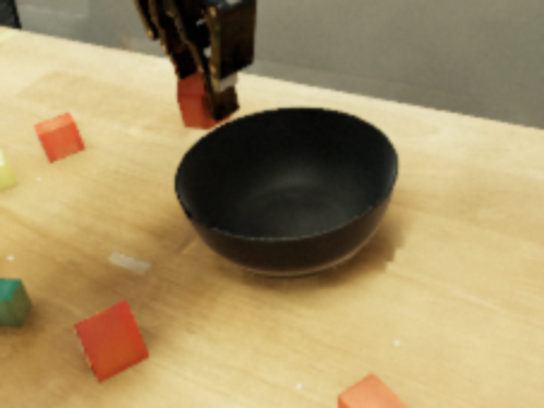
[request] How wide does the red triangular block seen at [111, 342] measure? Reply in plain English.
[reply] The real-world width of the red triangular block seen at [111, 342] is close to 1.6 in.
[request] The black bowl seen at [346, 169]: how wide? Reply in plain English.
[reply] The span of the black bowl seen at [346, 169] from edge to edge is 6.4 in.
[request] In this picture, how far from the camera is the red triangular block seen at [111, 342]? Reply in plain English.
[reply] The picture puts the red triangular block seen at [111, 342] at a depth of 18.7 in.
